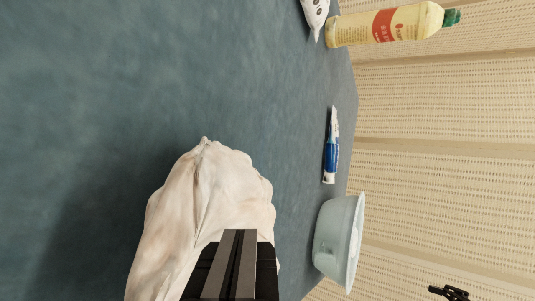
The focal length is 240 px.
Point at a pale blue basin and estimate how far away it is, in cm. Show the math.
Pixel: (327, 229)
Opposite edges: (331, 279), (343, 196)
Span in pixels = √((343 − 331)² + (279 − 196)²) = 84 px
Real span ≈ 20.4 cm
Depth = focal length × real span / span in pixels = 240 × 20.4 / 84 = 58.3 cm
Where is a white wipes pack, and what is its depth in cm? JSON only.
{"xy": [319, 8], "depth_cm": 36.0}
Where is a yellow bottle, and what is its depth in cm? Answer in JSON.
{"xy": [420, 24], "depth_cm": 41.8}
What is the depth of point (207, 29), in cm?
20.5
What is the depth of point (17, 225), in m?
0.11
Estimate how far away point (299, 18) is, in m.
0.38
